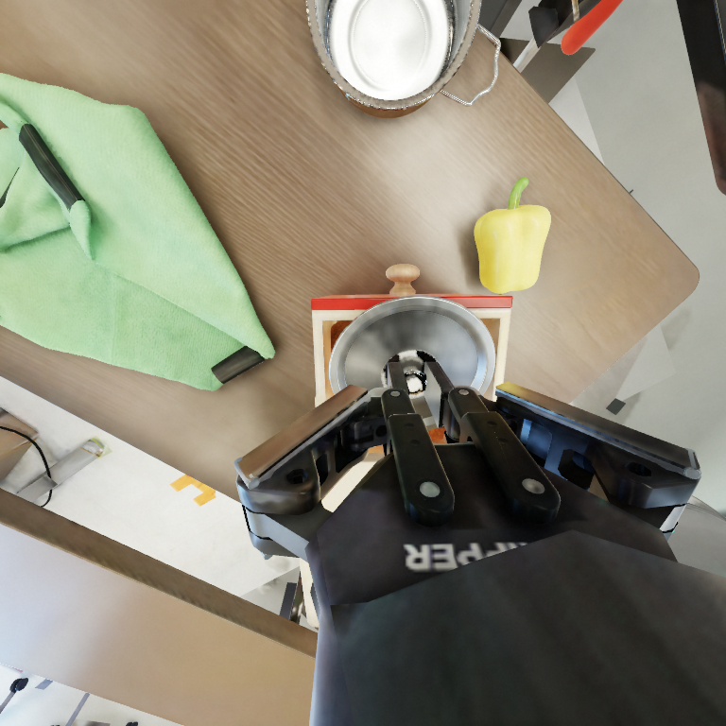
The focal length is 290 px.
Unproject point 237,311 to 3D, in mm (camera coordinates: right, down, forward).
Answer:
(-105, -43, 241)

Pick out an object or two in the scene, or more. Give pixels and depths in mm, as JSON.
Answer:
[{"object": "green cloth", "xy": [143, 248], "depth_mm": 230}, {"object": "yellow bell pepper", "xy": [507, 265], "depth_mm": 203}, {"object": "silver pot", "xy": [394, 68], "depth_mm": 196}]

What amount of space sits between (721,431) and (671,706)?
69.61 inches

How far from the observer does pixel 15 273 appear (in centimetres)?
24.2

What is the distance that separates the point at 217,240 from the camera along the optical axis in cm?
22.8

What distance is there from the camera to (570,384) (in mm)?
276

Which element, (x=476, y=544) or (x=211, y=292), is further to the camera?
(x=211, y=292)

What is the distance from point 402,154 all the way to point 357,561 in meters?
0.251

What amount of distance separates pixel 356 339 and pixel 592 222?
8.65 inches

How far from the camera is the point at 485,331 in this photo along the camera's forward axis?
15.6 cm

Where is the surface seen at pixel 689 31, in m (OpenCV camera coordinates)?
(0.195, -0.198, 0.172)

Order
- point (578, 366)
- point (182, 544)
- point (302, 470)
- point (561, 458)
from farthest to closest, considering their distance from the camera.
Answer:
point (182, 544), point (578, 366), point (561, 458), point (302, 470)

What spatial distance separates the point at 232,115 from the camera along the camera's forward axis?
0.678 feet

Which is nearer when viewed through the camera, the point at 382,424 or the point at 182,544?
the point at 382,424

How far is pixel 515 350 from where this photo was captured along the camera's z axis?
0.265 meters

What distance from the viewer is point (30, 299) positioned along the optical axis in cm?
25.0

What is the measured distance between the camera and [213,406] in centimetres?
28.7

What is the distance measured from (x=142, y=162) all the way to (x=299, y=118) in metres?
0.111
